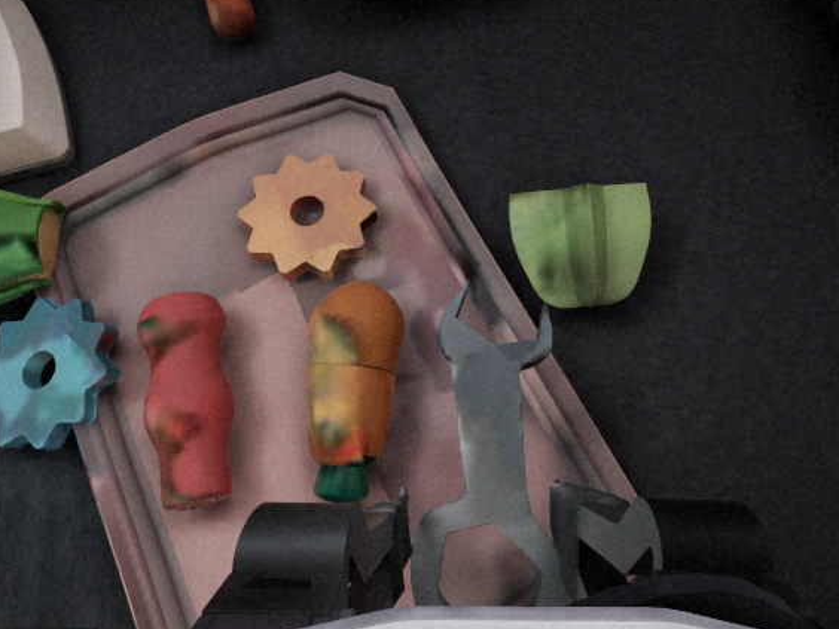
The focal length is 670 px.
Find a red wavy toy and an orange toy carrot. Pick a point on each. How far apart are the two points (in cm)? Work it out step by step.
Red wavy toy: pixel (183, 442), depth ≈ 21.2 cm
Orange toy carrot: pixel (347, 420), depth ≈ 21.1 cm
Gap in the image plane ≈ 5.2 cm
Depth gap = 21.2 − 21.1 = 0.1 cm
Total distance = √(gap in the image plane² + depth gap²) = √(5.2² + 0.1²) = 5.2 cm
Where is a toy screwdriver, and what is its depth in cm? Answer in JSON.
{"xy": [229, 26], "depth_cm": 29.8}
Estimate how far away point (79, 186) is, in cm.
26.6
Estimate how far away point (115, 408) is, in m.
0.237
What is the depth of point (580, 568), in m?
0.157
